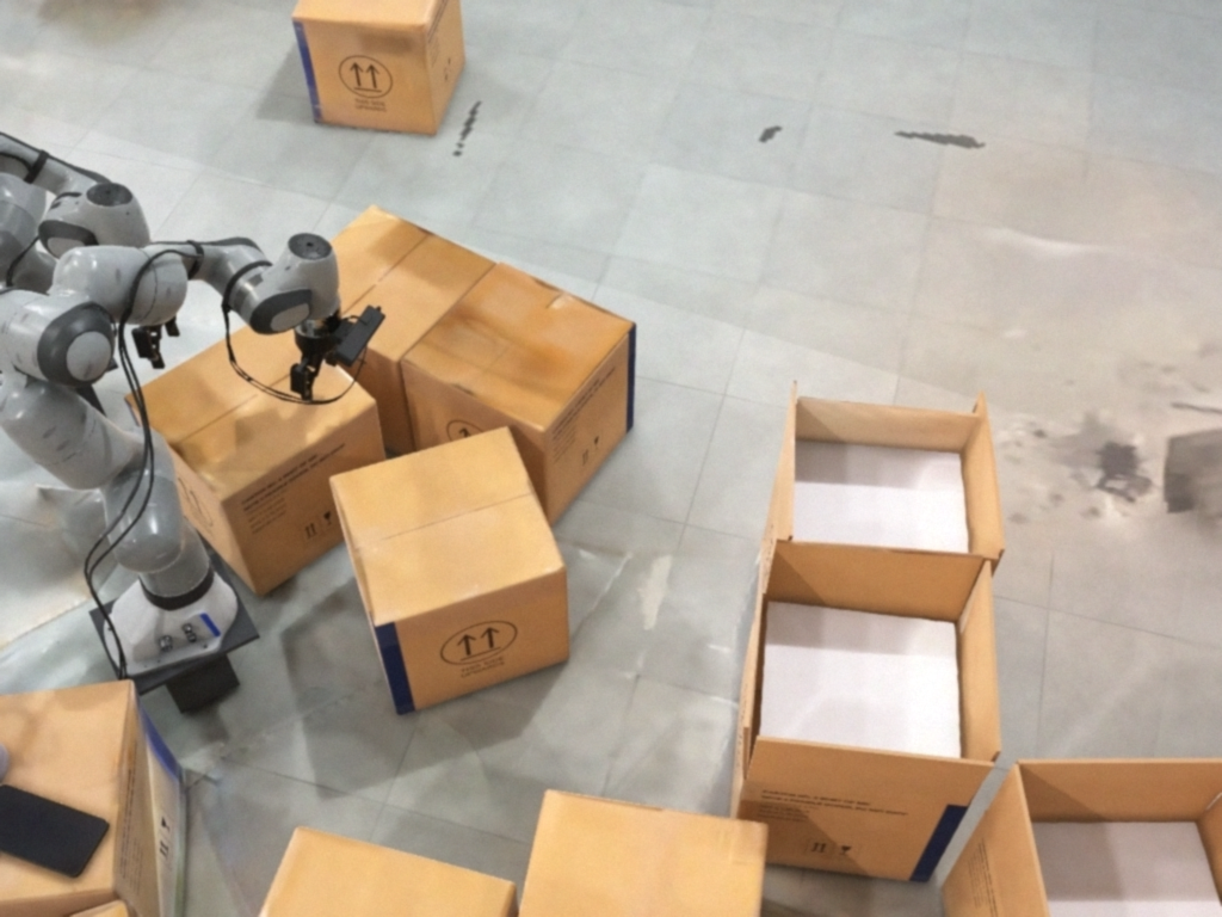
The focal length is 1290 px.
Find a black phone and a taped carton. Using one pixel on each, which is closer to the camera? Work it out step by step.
Black phone: at (60, 830), depth ≈ 185.8 cm
Taped carton: at (421, 579), depth ≈ 215.1 cm
Compare the depths: 185.8 < 215.1
Answer: black phone
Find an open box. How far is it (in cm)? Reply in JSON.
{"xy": [852, 431], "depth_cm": 226.2}
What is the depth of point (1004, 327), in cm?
296.4
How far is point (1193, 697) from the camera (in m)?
2.378
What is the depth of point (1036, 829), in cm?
190.6
